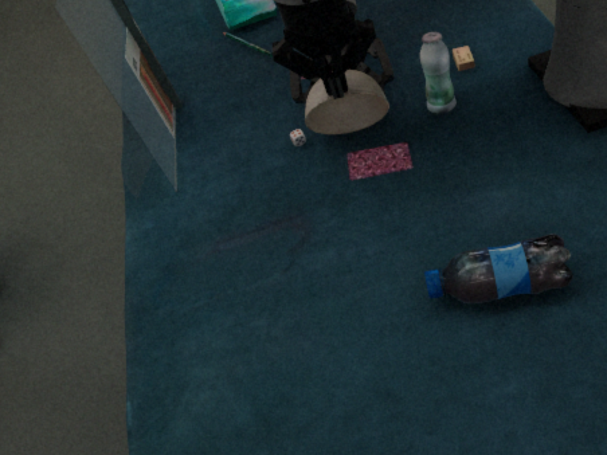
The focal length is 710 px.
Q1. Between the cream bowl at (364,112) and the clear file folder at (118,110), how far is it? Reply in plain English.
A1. The actual distance between the clear file folder at (118,110) and the cream bowl at (364,112) is close to 13.6 inches.

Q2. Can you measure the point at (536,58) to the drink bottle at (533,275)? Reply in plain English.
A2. A straight line from the point at (536,58) to the drink bottle at (533,275) would be 16.3 inches long.

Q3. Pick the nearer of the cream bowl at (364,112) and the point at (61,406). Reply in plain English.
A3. Weighing the cream bowl at (364,112) against the point at (61,406) for camera distance, the nearer is the cream bowl at (364,112).

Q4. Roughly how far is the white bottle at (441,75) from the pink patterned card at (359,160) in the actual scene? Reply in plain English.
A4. A string stretched from the white bottle at (441,75) to the pink patterned card at (359,160) would measure 6.2 inches.

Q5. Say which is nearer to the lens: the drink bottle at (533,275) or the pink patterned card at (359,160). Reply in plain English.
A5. In the depth comparison of the drink bottle at (533,275) and the pink patterned card at (359,160), the closer one is the drink bottle.

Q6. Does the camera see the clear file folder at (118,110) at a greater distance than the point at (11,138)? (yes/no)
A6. No.

